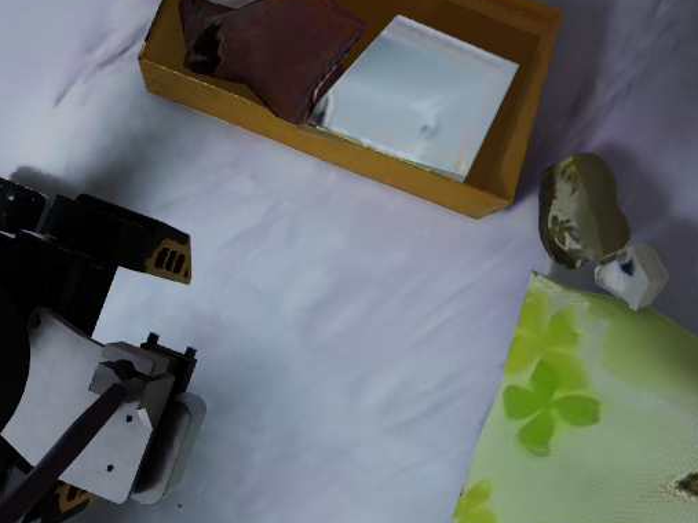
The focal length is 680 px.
Relative to the camera, the reddish-brown wrapping at (296,68) sits at a depth of 24 inches.
The camera sees the surface at (174,410) at a depth of 10 inches.
The white rectangular block at (420,101) lies at roughly 25 inches from the camera.
The surface at (515,2) appears at a camera distance of 25 inches.
As far as I can tell, the surface at (516,90) is 26 inches from the camera.
Comparing the surface at (304,14) and the surface at (127,392), the more distant object is the surface at (304,14).
The camera sees the surface at (596,168) at a depth of 25 inches.
The estimated depth of the surface at (98,291) from the camera is 11 inches.
